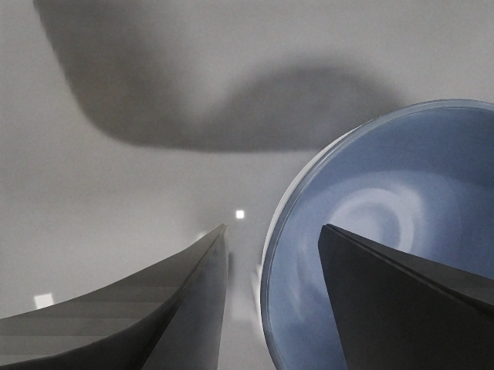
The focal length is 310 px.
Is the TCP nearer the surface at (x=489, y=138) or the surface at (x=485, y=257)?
The surface at (x=489, y=138)

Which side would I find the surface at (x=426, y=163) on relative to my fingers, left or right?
Right

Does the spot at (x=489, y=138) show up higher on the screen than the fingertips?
Yes

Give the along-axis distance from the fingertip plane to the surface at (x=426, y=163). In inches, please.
Roughly 2.0 inches

